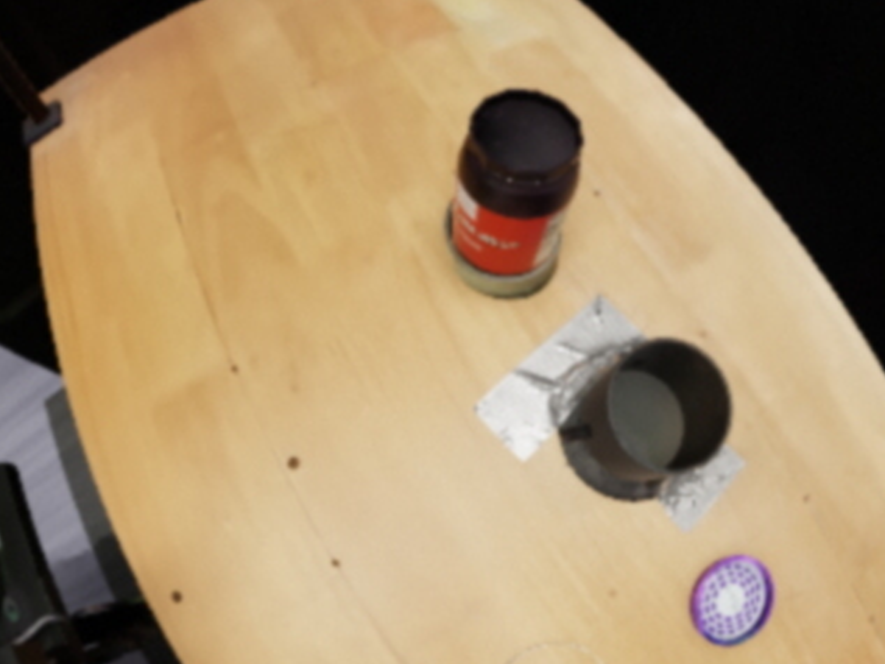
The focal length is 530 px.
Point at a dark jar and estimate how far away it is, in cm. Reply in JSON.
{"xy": [537, 166], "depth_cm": 25.9}
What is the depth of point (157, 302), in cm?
33.3
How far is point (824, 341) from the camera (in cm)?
39.3
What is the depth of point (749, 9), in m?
0.56
